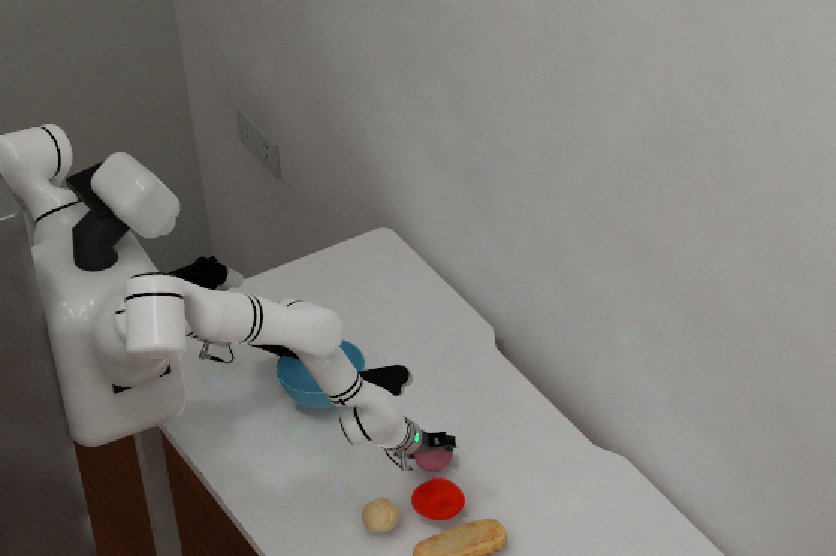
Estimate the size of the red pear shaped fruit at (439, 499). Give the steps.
Real size: about 8.6 cm
Opposite edges: (411, 499), (465, 499)
Size in pixels = 465 - 411 = 54 px
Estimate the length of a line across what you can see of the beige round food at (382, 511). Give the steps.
Real size: about 5.7 cm
Opposite edges: (367, 527), (393, 502)
Size in pixels = sqrt((393 - 367)^2 + (527 - 502)^2) = 36 px
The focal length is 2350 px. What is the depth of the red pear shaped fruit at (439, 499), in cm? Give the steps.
Depth = focal length * real size / size in pixels = 2350 * 8.6 / 54 = 374.3 cm
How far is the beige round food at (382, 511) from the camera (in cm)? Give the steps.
Depth = focal length * real size / size in pixels = 2350 * 5.7 / 36 = 372.1 cm
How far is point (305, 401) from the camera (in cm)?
392.1
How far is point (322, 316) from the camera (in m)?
3.321
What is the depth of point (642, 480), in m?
3.791
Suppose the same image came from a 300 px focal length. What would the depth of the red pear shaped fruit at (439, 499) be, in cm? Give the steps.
Depth = focal length * real size / size in pixels = 300 * 8.6 / 54 = 47.8 cm
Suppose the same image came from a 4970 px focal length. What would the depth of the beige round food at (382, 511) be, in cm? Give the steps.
Depth = focal length * real size / size in pixels = 4970 * 5.7 / 36 = 786.9 cm
